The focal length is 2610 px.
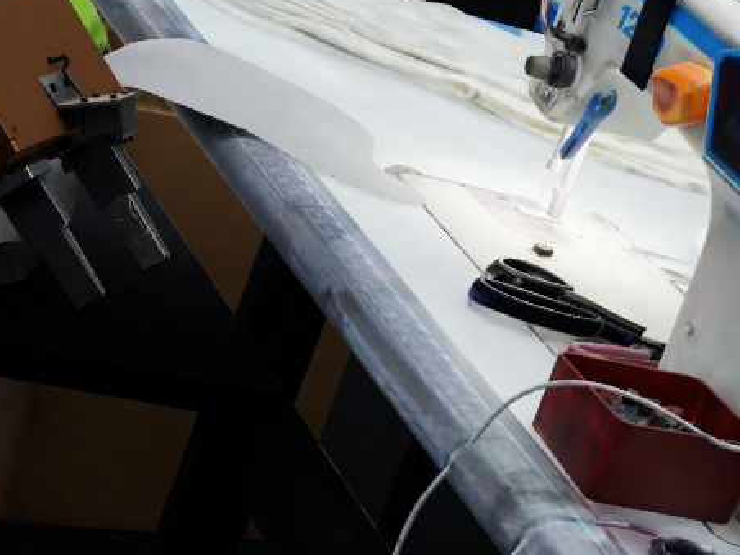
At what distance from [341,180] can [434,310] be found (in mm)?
201

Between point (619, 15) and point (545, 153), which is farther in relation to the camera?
point (545, 153)

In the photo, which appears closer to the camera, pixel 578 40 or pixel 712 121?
pixel 712 121

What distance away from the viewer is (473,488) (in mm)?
1368

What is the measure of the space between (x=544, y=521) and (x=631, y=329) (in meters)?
0.315

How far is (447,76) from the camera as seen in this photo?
80.71 inches

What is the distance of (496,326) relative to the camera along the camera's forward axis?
1.569m

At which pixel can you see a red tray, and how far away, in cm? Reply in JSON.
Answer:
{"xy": [622, 462], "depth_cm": 134.9}

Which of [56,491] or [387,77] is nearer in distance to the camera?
[387,77]

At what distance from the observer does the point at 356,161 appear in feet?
5.829

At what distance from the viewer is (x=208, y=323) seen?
2.279 metres

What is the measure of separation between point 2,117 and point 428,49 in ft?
2.823

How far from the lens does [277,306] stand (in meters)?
2.271

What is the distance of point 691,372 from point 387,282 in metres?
0.203

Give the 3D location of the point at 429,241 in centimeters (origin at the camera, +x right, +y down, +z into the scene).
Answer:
(3.9, -2.3, 168.1)

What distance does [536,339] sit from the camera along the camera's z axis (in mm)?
1572

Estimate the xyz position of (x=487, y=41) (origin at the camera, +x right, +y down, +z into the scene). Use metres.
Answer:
(0.098, -0.198, 2.190)

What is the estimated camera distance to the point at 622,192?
197.0 centimetres
